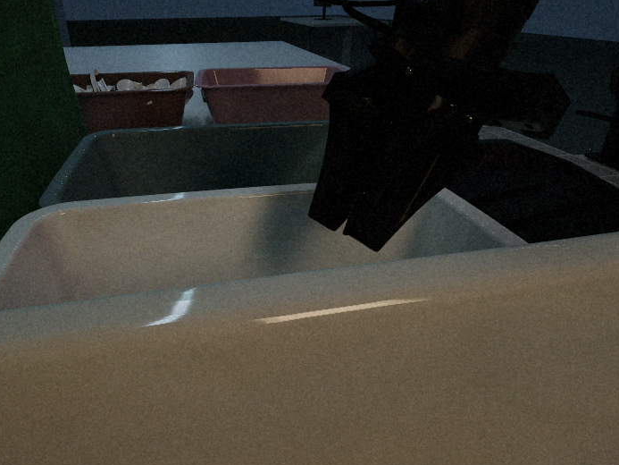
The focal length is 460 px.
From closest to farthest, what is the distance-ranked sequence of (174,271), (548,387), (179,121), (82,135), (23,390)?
(23,390) < (548,387) < (174,271) < (82,135) < (179,121)

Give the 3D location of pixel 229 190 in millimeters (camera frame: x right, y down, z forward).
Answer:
(-61, -31, 338)

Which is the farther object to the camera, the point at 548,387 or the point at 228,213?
the point at 228,213

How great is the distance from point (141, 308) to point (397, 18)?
216 mm

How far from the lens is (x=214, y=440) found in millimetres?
126

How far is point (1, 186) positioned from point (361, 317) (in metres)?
0.324

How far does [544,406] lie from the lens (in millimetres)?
161

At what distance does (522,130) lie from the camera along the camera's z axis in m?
0.209

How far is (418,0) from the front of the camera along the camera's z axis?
0.241 metres

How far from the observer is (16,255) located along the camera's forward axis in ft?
0.821

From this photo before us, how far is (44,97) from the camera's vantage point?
0.452m

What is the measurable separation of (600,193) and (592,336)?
528 millimetres

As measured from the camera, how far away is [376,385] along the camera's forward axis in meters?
0.135

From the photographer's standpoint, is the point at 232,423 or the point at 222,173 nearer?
the point at 232,423

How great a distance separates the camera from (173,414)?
0.118 meters

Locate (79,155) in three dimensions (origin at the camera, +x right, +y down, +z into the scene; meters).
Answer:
(-0.220, -0.074, 0.421)

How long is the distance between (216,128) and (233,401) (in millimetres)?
442

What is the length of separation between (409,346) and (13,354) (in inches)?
3.99

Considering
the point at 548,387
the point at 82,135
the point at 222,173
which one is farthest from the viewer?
the point at 82,135

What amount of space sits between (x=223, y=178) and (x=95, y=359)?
0.446 m

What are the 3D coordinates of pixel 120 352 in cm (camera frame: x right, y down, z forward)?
(-4.6, 2.9, 10.6)

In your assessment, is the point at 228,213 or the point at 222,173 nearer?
the point at 228,213

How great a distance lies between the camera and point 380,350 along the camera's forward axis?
5.12 inches
